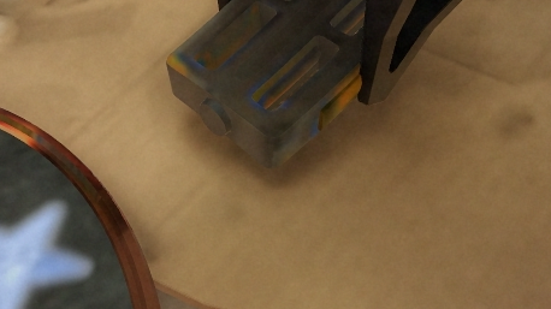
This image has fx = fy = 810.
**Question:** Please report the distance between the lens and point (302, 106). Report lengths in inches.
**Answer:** 11.9 inches

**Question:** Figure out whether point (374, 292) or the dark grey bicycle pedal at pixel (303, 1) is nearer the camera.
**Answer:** Point (374, 292)

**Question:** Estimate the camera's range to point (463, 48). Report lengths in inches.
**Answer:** 14.5 inches

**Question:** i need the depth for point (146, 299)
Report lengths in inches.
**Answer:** 10.5 inches

